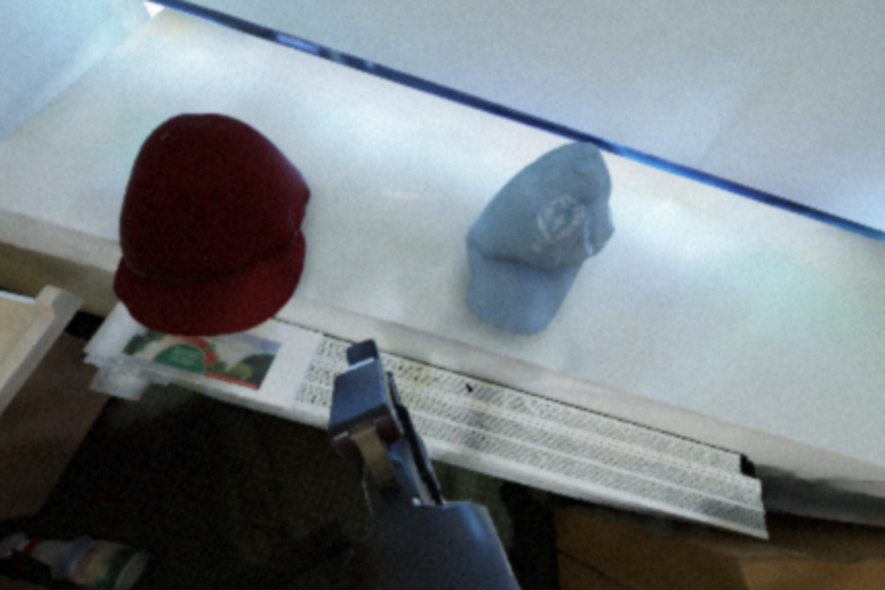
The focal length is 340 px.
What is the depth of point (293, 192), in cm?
40.4
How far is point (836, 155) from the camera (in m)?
0.452
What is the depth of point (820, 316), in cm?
50.1
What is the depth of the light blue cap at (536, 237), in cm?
38.1
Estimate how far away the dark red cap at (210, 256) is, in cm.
34.8
